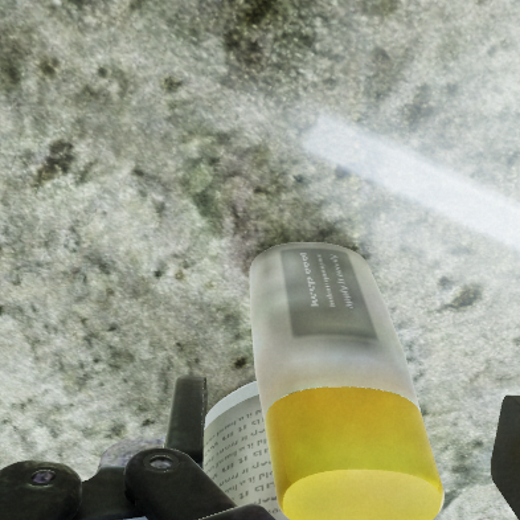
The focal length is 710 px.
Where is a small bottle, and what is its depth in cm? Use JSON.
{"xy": [331, 335], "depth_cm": 18.9}
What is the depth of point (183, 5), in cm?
20.8
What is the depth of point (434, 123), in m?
0.224
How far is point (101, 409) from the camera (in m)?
0.285
